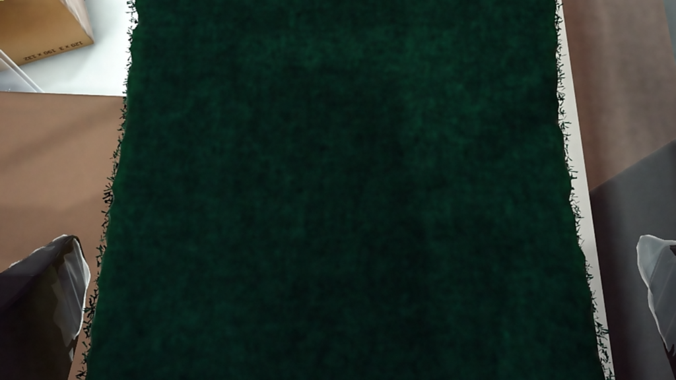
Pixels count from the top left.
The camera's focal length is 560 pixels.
| 3D distance between point x=375, y=316 and point x=205, y=149 (meters) | 0.033 |
| 3D distance between point x=637, y=126 and point x=529, y=375 (meters) | 1.254 |
| 3D distance between point x=576, y=269 and point x=611, y=234 (meters) | 0.750 |
| point x=92, y=120 z distance from camera (meters) | 0.145 |
